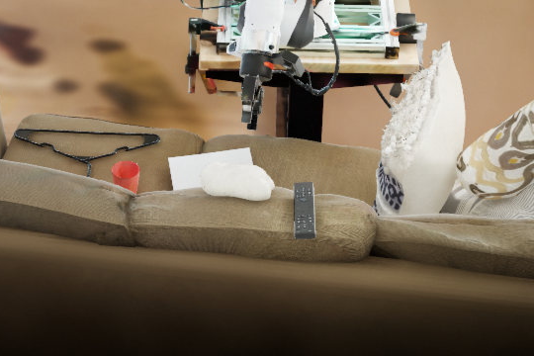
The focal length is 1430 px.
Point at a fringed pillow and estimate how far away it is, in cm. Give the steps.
Position in the image: (416, 141)
Edges: (387, 124), (464, 135)
Size in the image = √((464 − 387)² + (135 − 124)²) = 78 px
Real size ≈ 19.6 cm
Depth = focal length × real size ÷ size in the image = 1430 × 19.6 ÷ 78 = 359.3 cm
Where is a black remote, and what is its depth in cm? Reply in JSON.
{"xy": [307, 212], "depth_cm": 313.1}
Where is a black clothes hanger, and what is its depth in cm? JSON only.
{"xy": [152, 136], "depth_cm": 405.1}
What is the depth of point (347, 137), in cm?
493.2
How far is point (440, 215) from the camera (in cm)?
320.1
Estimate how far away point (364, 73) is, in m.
3.96
